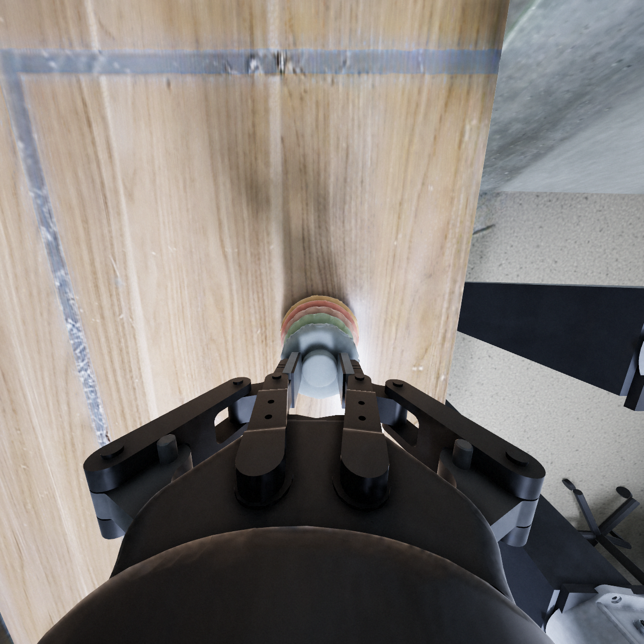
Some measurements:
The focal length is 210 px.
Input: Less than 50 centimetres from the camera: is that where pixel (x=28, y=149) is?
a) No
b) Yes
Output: b
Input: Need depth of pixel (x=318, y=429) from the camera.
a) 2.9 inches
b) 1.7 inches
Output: a
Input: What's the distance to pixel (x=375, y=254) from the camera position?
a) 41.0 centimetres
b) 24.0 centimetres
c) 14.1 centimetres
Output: b
